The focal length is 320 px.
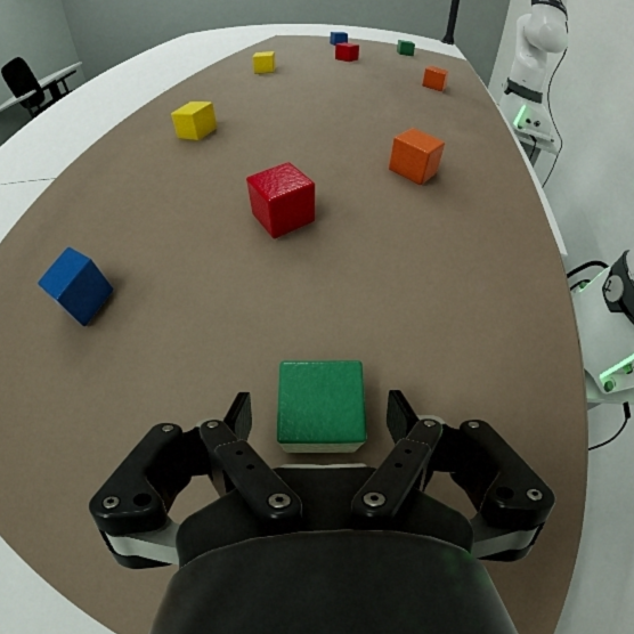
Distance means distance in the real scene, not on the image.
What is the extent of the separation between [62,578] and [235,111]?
67.5cm

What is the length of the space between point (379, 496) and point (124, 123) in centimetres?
74.6

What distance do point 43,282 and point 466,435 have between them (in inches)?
13.30

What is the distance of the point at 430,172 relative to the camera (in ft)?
1.15

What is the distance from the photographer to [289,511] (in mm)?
70

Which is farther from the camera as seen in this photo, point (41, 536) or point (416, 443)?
point (41, 536)

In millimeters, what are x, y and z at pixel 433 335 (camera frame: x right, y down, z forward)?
(96, 15, 249)

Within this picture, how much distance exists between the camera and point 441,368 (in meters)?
0.23

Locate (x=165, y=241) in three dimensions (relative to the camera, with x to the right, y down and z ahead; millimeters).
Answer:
(-159, -80, 303)

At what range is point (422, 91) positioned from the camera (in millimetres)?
559

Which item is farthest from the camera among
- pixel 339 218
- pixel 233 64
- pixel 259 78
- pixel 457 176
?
pixel 233 64

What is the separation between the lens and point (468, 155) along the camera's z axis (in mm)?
407

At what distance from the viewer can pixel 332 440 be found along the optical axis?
16.1 cm

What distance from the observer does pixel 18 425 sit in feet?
0.63

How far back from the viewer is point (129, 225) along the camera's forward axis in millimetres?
319

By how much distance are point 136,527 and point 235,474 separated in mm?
35

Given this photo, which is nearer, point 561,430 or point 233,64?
point 561,430
